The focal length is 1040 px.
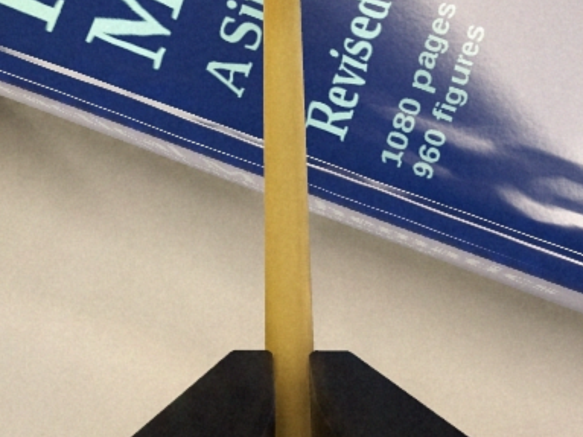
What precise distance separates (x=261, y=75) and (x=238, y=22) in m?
0.013

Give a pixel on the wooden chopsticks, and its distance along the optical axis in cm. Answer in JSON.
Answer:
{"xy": [280, 143], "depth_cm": 11.9}

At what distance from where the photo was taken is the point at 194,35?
0.746 ft

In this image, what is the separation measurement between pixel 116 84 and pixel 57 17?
0.80 inches

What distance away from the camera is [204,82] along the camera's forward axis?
0.226 meters

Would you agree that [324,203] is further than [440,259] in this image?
No

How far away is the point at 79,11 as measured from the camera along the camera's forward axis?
230mm

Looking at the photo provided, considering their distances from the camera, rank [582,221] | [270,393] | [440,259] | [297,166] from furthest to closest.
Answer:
[440,259], [582,221], [297,166], [270,393]

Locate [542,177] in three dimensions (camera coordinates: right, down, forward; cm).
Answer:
(5.2, -0.8, 21.9)

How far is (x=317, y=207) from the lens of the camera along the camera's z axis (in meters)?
0.247

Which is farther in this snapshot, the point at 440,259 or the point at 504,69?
the point at 440,259

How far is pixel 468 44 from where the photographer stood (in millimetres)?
223

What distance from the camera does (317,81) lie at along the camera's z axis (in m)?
0.224

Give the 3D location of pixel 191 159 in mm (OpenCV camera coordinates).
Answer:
(-24, -14, 247)

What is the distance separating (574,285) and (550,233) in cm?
1.2

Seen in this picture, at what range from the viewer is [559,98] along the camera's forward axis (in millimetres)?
220

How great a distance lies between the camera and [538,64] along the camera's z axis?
0.221m

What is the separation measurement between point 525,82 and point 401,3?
31mm
